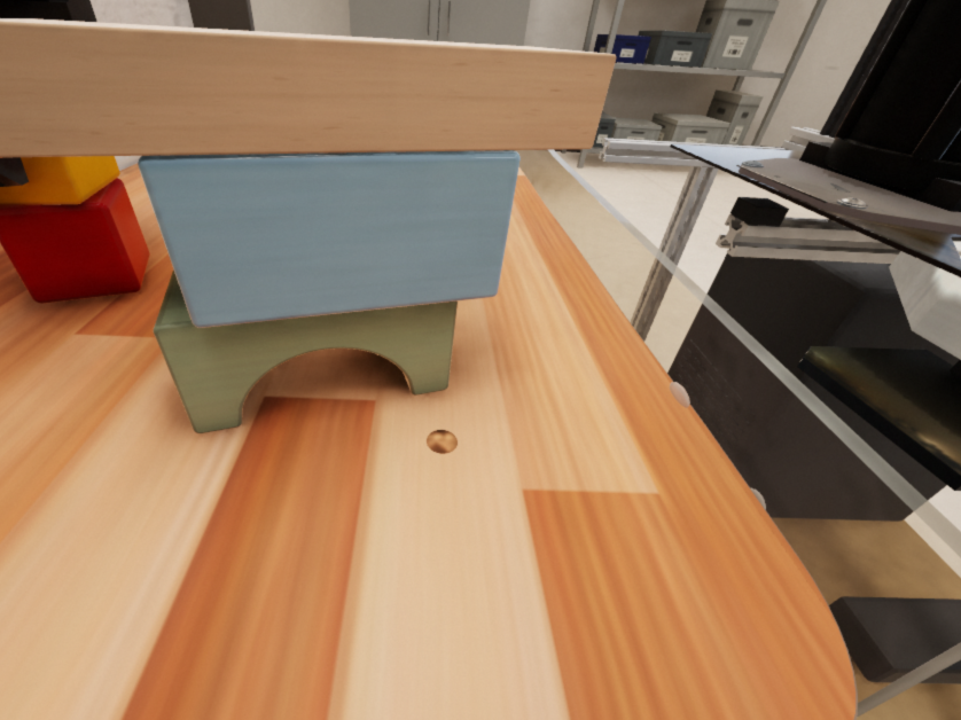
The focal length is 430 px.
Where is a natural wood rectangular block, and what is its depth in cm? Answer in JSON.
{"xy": [169, 104], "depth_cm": 5.7}
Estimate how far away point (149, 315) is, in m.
0.133
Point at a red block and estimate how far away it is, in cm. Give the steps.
Position in the image: (112, 236)
Endpoints: (60, 204), (81, 298)
Span in the image = sqrt((81 - 60)**2 + (298 - 204)**2) = 96 px
Real span ~ 3.0 cm
Depth = focal length * real span / span in the image = 430 * 3.0 / 96 = 13.4 cm
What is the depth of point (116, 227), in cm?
13.0
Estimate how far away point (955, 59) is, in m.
0.166
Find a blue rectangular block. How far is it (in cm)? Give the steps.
Position in the image: (379, 229)
Endpoints: (164, 241), (506, 236)
Span in the image = sqrt((506 - 164)**2 + (241 - 236)**2) = 342 px
Real span ~ 5.9 cm
Depth = focal length * real span / span in the image = 430 * 5.9 / 342 = 7.4 cm
